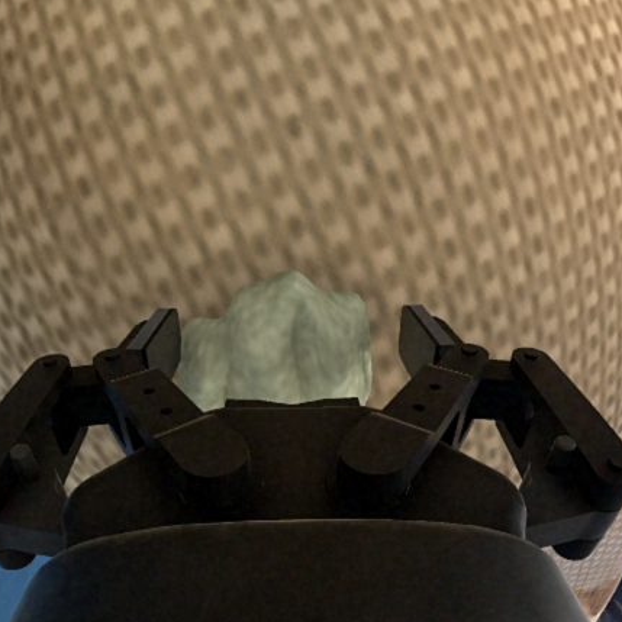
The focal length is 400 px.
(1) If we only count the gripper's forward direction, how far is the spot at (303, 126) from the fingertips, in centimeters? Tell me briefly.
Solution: The spot at (303, 126) is 1.0cm ahead.
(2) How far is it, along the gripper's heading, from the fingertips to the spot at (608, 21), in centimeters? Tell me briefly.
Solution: 0.9cm ahead.
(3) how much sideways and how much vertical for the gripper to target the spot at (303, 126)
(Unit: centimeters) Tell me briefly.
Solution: Slide 0.5cm to the right and 7.6cm up.
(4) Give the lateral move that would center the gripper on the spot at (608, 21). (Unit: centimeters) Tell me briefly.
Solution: 15.9cm to the right or so.
